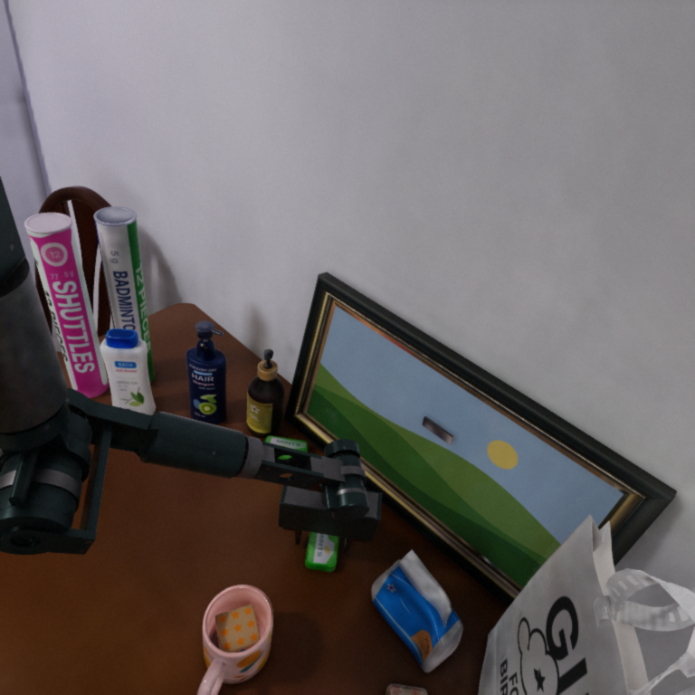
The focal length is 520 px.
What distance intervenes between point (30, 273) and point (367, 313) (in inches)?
23.81

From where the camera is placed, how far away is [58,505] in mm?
399

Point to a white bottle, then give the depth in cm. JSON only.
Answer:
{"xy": [117, 359], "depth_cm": 96.8}

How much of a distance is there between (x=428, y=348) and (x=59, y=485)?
0.558 meters

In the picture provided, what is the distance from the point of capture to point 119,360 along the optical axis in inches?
38.18

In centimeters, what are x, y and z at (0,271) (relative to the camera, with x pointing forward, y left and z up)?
(30.6, 20.5, 4.5)

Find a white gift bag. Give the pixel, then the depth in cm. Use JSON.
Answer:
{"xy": [590, 609], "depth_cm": 55.2}

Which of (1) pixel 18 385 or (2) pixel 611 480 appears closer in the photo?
(1) pixel 18 385

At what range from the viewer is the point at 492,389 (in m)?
0.769

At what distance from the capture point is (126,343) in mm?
952

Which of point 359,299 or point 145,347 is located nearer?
point 359,299

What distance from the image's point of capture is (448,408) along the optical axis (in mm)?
851

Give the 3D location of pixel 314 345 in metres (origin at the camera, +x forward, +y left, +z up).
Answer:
(1.004, 0.064, 0.004)

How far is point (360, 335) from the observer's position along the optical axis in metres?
0.930

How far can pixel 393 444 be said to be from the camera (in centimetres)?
95.3

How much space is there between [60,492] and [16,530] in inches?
1.46

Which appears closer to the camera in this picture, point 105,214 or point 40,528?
point 40,528

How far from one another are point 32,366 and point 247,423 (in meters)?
0.742

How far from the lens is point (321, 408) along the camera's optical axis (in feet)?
3.453

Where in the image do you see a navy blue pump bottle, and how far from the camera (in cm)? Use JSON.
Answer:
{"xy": [205, 360], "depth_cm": 97.7}
